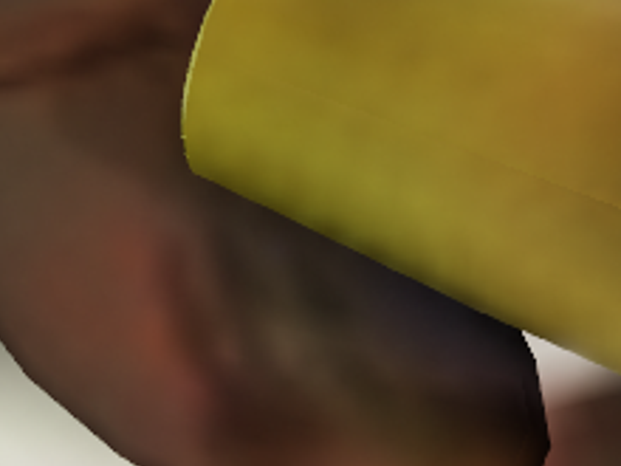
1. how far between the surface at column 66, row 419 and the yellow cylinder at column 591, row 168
The direct distance between the surface at column 66, row 419 and the yellow cylinder at column 591, row 168 works out to 67mm.
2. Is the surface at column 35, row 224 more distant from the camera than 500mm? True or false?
false
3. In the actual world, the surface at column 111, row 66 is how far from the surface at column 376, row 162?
Between the surface at column 111, row 66 and the surface at column 376, row 162, the distance is 44mm.
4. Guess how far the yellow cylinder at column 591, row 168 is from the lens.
The yellow cylinder at column 591, row 168 has a depth from the camera of 194mm.
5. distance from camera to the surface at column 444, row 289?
Along the camera's viewing axis, the surface at column 444, row 289 is 214mm out.
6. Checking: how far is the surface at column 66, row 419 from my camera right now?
The surface at column 66, row 419 has a depth from the camera of 224mm.
